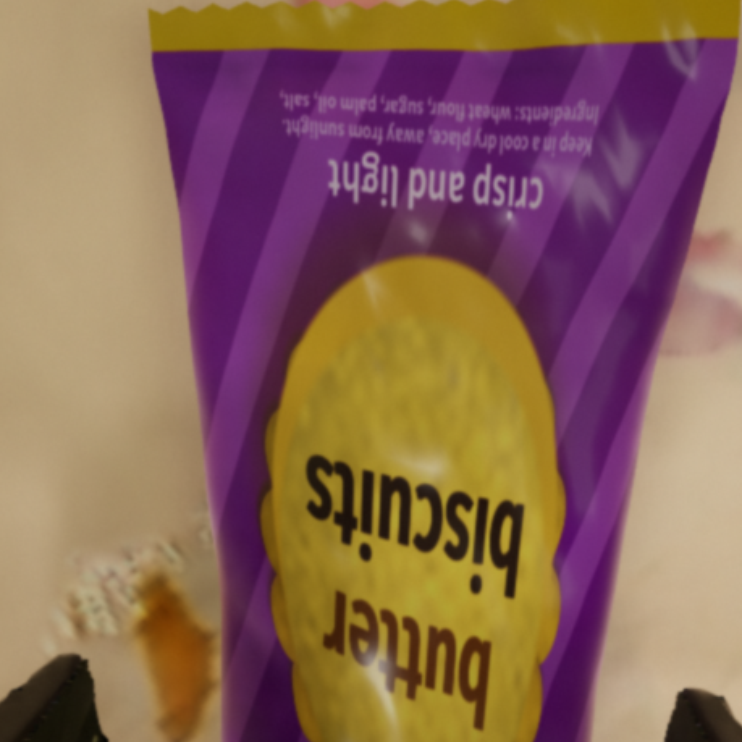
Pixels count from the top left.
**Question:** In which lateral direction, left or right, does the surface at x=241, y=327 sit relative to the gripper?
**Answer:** left

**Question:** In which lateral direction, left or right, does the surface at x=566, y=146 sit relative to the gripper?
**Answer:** right

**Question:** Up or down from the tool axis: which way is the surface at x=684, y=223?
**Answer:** up

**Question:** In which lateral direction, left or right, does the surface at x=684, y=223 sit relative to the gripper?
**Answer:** right

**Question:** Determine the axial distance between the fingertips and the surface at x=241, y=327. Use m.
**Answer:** approximately 0.027 m

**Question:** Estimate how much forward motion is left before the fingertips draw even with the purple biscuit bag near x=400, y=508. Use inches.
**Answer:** approximately 0.6 in

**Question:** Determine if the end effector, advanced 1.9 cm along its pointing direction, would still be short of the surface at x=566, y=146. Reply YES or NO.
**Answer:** YES

